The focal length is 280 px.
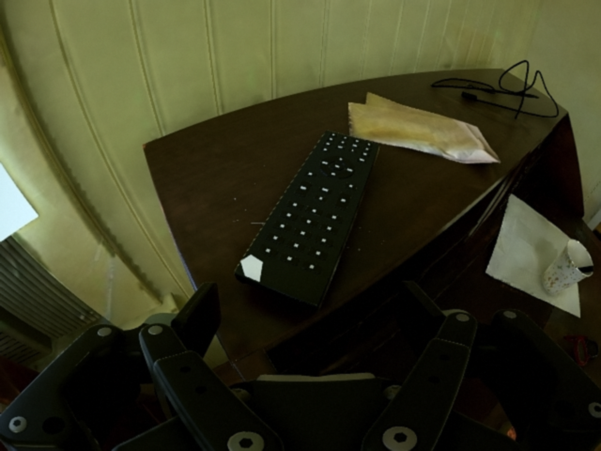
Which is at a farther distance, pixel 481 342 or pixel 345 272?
pixel 345 272

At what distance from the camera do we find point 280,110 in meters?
0.31

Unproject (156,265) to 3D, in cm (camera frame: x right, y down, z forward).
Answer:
(-26.9, 7.4, 46.7)

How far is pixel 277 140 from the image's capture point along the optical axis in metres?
0.27

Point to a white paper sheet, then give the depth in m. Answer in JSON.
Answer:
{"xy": [514, 267], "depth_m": 0.458}

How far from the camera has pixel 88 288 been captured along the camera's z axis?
0.37 meters

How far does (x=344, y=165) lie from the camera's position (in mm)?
209

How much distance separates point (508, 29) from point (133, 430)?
1743 millimetres

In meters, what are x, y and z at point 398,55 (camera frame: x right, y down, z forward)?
(0.189, -0.327, 0.443)

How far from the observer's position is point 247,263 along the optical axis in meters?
0.15

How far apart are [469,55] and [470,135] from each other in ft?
1.65

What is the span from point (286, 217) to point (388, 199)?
3.78 inches

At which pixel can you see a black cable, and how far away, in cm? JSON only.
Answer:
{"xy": [467, 96], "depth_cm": 37.8}

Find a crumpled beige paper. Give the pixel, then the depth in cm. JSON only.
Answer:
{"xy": [401, 125], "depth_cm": 29.2}

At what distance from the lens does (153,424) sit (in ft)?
2.36

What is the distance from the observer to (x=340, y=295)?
0.17 metres

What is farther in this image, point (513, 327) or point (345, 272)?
point (345, 272)

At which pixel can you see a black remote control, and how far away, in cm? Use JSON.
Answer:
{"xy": [303, 214], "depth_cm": 17.7}

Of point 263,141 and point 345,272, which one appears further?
point 263,141

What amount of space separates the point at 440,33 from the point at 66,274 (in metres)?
0.85

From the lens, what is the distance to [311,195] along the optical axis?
7.38 inches

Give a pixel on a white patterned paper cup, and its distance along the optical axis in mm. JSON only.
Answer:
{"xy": [556, 273], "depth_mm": 386}
